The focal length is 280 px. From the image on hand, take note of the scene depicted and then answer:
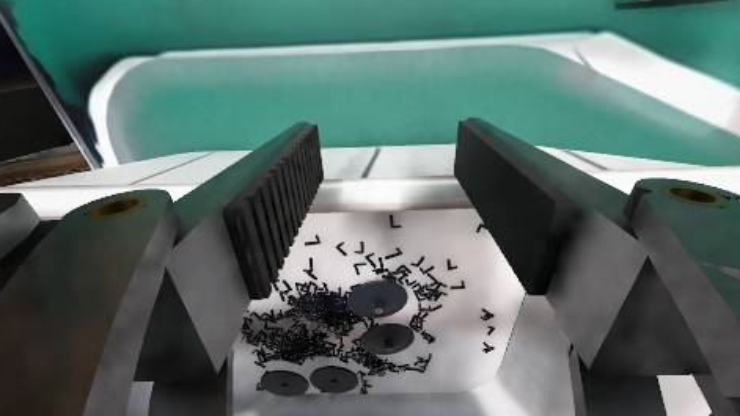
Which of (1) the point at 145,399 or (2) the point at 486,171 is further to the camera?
(1) the point at 145,399

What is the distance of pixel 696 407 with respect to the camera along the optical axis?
194 mm

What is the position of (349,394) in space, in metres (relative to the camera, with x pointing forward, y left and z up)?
(0.420, 0.028, -0.271)

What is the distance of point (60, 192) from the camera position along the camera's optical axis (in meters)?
0.12

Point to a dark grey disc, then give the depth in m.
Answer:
(391, 338), 0.331 m

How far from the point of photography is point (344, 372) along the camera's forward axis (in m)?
0.36

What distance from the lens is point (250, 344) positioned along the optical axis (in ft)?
1.17

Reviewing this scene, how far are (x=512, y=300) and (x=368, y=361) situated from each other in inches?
7.58

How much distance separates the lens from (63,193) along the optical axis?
0.375 feet

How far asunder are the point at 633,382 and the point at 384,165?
0.14 meters

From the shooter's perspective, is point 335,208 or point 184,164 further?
point 184,164

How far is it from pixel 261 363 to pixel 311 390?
0.304 ft

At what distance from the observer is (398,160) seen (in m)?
0.17

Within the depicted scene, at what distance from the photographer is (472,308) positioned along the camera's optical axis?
31.0cm

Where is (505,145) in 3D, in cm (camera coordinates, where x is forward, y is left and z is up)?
(6.8, -3.4, 1.6)

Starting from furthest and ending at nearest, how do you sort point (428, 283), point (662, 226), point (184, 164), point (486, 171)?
point (428, 283) > point (184, 164) > point (486, 171) > point (662, 226)

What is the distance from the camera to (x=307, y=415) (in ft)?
1.34

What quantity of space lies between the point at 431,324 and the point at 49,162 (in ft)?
2.49
